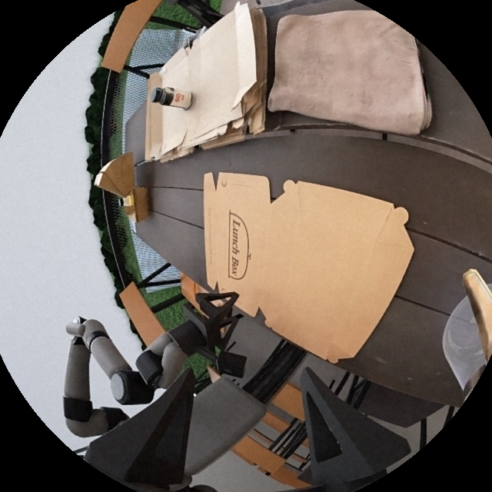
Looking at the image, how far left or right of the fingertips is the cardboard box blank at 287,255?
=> right by 59mm
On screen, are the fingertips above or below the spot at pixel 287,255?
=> below
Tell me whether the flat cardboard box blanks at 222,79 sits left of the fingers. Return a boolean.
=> true
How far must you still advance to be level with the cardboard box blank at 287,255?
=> roughly 186mm
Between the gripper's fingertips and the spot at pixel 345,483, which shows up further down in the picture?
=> the spot at pixel 345,483
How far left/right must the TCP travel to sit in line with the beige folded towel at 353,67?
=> right by 113mm
